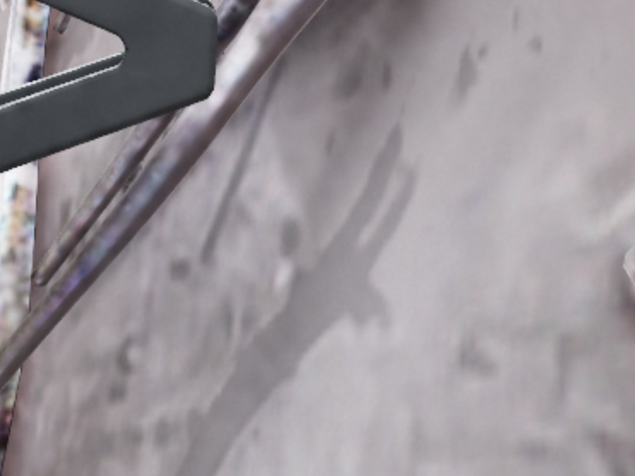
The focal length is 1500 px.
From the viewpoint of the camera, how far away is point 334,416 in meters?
0.269

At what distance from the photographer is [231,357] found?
0.299 meters

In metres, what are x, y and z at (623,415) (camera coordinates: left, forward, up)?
(-0.042, 0.218, -0.025)

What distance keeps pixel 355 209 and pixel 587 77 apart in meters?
0.056

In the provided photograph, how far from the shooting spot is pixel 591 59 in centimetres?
23.9

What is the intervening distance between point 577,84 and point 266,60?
0.187ft

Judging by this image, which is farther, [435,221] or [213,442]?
[213,442]

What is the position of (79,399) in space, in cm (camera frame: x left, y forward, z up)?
(5.5, 34.3, -3.7)

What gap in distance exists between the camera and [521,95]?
0.250 metres

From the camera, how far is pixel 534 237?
24.0 cm

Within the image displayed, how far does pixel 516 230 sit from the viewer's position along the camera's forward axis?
0.800 feet

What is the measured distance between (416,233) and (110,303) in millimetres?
102

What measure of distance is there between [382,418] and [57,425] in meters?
0.116

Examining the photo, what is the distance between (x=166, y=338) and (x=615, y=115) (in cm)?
12.2

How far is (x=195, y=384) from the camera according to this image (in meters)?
0.307

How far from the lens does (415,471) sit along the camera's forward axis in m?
0.250

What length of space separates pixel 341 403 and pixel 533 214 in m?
0.052

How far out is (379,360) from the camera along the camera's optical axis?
26.3 centimetres

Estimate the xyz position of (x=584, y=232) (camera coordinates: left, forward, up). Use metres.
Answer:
(-0.039, 0.232, 0.001)
